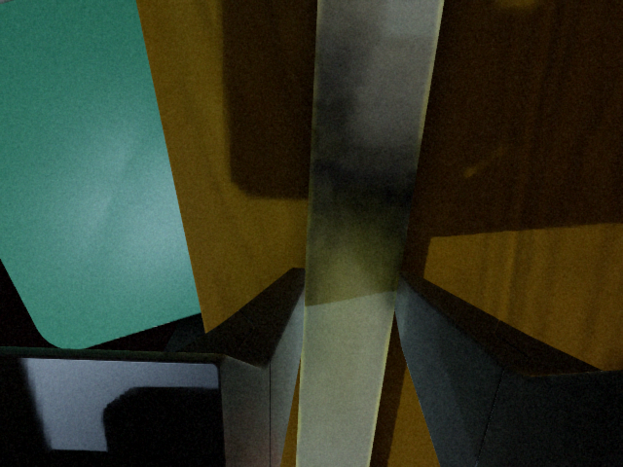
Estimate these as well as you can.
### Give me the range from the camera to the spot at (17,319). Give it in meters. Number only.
1.039

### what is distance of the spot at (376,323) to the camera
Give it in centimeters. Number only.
11.1

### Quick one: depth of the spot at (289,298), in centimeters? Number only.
8.2

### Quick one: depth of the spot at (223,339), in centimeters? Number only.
6.3

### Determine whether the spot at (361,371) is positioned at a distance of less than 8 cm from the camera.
No.

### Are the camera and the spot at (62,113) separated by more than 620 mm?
No.

